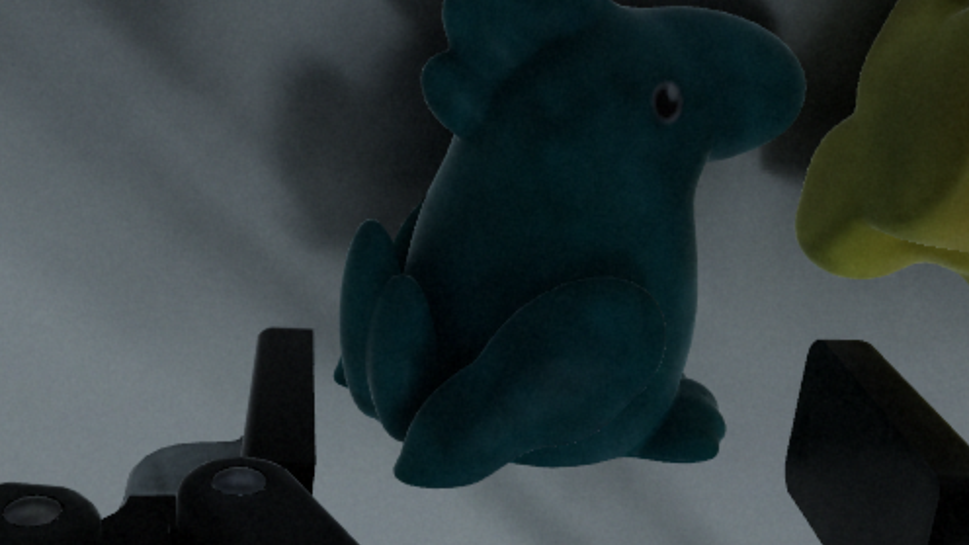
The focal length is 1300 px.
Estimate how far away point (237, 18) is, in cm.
19.4
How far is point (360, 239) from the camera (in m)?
0.185
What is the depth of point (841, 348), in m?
0.156
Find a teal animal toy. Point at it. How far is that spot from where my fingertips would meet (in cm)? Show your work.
Where the fingertips would meet: pixel (545, 381), depth ≈ 17.1 cm
Teal animal toy: pixel (577, 254), depth ≈ 17.4 cm
Forward = object depth - fingertip depth = 17.4 - 17.1 = 0.3 cm
Right of the fingertips ≈ 0.5 cm
Down from the fingertips ≈ -1.7 cm
Straight-line distance = √(forward² + right² + down²) = √(0.3² + 0.5² + (-1.7)²) = 1.8 cm
